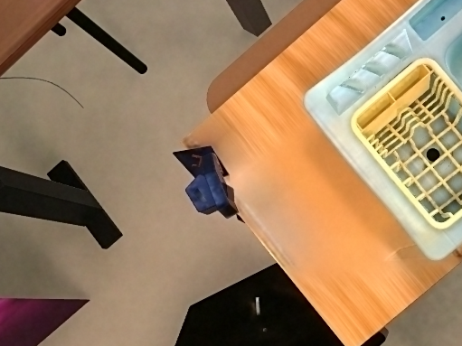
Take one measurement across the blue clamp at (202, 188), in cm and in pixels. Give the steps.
Real size ≈ 5.5 cm
Opposite edges: (187, 194), (225, 181)
Apparent size = √((225 - 187)² + (194 - 181)²) = 40 px
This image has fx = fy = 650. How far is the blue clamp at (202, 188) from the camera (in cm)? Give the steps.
Distance = focal length × real size / apparent size = 650 × 5.5 / 40 = 89.4 cm
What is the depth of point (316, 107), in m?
0.822
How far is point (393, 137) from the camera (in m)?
0.857
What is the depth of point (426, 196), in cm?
83.9
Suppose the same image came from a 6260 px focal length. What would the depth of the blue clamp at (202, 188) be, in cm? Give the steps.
Distance = focal length × real size / apparent size = 6260 × 5.5 / 40 = 860.8 cm
